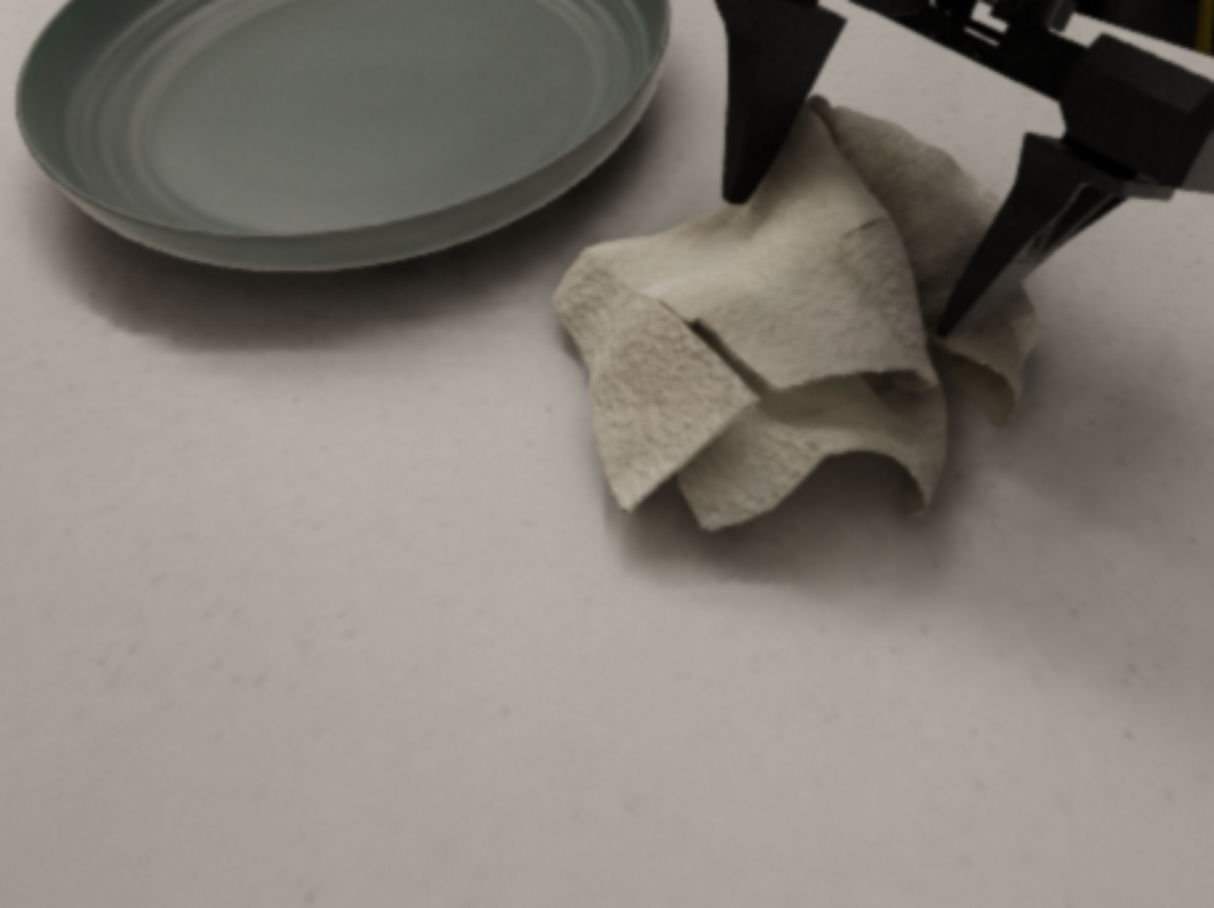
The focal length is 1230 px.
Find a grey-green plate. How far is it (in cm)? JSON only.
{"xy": [243, 126], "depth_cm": 49.3}
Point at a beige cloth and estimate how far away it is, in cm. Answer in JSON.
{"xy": [779, 338], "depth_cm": 35.8}
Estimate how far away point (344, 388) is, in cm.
40.3
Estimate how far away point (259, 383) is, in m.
0.405
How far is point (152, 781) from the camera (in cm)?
31.2
